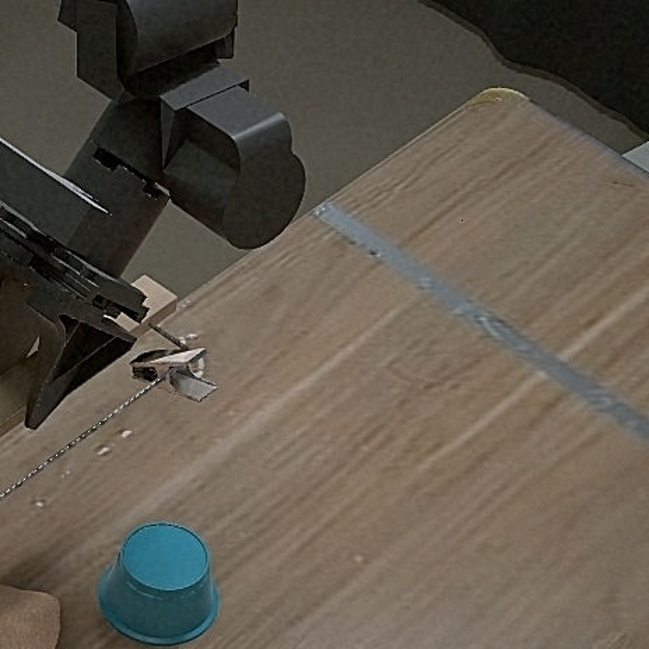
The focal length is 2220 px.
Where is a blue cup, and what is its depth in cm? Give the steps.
Location: (181, 588)
Endpoints: (158, 522), (158, 645)
Apparent span = 645 − 522 = 123 px
Real span ≈ 7.7 cm
Distance = focal length × real span / apparent span = 2220 × 7.7 / 123 = 139.0 cm
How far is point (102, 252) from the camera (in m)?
1.20
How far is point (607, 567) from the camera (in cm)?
144.0
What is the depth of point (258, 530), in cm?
143.4
